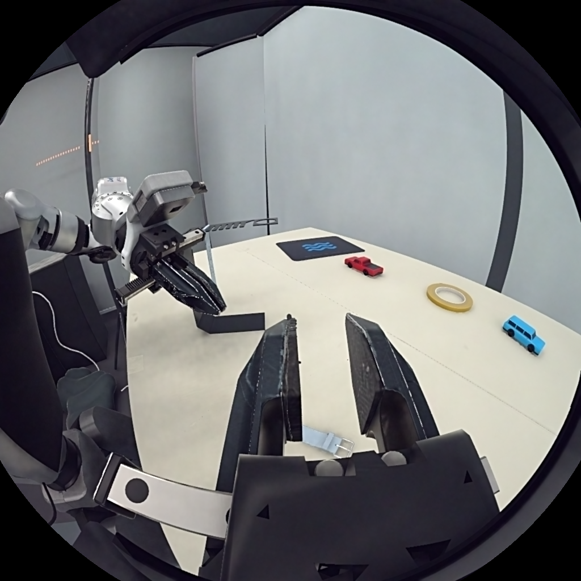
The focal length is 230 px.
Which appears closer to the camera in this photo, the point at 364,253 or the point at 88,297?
the point at 364,253

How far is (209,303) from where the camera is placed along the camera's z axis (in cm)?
19.3

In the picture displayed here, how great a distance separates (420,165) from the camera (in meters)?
0.628

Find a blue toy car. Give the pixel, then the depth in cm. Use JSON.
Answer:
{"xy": [526, 331], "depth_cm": 26.6}

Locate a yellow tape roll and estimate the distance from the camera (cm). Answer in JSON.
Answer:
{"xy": [464, 308], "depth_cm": 38.7}

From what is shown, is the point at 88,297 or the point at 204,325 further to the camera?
the point at 88,297

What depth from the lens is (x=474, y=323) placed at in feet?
1.172

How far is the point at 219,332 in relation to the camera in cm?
38.1

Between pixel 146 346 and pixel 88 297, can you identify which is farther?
pixel 88 297

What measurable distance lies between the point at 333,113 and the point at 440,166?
0.537 metres

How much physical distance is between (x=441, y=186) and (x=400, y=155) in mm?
191

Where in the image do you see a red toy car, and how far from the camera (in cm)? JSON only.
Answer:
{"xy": [372, 268], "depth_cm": 54.9}

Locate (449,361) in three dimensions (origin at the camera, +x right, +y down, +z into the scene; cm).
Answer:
(24.2, 10.9, 28.5)

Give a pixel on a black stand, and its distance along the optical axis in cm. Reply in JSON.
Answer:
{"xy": [256, 320], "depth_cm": 40.8}

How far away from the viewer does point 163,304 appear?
47.2 cm

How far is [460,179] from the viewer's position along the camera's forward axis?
533 millimetres

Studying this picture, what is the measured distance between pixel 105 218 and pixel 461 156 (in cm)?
86.5

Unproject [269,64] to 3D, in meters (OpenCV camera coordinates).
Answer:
(-0.132, -1.395, 0.946)

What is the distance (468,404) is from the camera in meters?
0.213

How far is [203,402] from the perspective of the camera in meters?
0.254

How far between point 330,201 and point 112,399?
1566mm
